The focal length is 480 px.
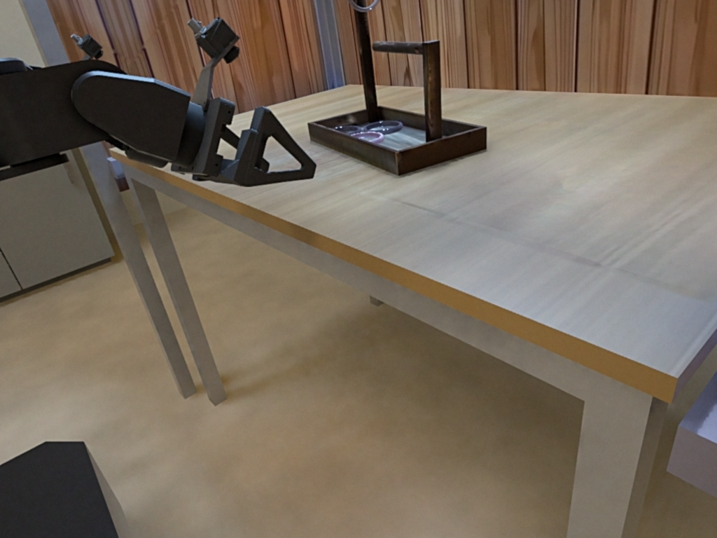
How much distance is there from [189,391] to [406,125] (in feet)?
3.352

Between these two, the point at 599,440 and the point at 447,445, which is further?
the point at 447,445

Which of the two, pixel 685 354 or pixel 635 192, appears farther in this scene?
pixel 635 192

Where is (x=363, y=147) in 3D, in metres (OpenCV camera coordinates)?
(0.008, -0.176, 0.695)

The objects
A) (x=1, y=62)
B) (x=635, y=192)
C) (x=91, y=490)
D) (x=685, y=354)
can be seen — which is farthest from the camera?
(x=91, y=490)

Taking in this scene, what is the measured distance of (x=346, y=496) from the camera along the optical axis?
1067 millimetres

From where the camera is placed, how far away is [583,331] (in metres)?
0.316

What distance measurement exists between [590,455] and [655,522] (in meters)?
0.782

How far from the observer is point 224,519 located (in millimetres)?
1056

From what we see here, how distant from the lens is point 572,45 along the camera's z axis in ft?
3.007

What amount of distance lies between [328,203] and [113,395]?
4.035 ft

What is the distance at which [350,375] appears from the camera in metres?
1.413

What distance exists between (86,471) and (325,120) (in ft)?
2.600

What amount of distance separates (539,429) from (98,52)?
119.3 centimetres

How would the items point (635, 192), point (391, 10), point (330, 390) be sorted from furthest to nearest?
1. point (330, 390)
2. point (391, 10)
3. point (635, 192)

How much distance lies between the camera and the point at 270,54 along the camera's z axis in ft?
4.292

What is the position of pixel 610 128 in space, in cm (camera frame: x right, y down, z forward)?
(36.8, -20.5, 70.1)

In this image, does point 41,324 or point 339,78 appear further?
point 41,324

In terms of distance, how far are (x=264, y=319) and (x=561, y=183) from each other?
1345mm

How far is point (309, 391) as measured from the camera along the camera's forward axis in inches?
54.06

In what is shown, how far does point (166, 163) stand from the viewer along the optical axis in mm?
412

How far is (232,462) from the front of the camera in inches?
46.79

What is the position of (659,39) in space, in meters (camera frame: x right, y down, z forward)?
(0.505, -0.385, 0.807)
